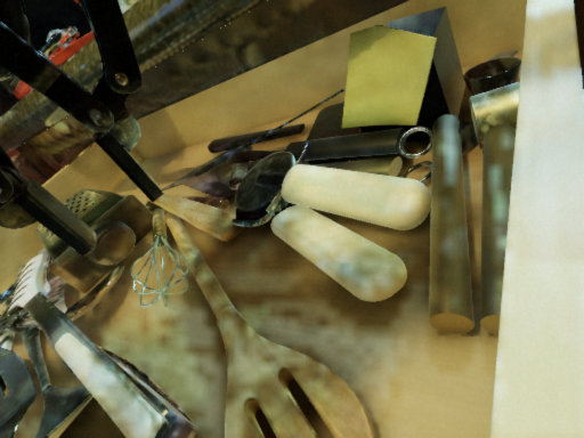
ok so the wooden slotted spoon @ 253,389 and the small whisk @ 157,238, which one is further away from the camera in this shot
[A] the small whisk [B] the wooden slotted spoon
A
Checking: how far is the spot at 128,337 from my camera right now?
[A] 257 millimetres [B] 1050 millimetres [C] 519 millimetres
A
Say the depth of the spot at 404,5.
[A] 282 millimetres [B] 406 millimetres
A
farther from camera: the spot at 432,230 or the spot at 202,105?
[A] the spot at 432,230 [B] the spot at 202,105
B
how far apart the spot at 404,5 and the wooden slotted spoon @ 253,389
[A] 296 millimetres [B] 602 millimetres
A
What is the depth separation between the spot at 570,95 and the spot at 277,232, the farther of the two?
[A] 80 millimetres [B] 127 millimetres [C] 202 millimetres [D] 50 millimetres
B
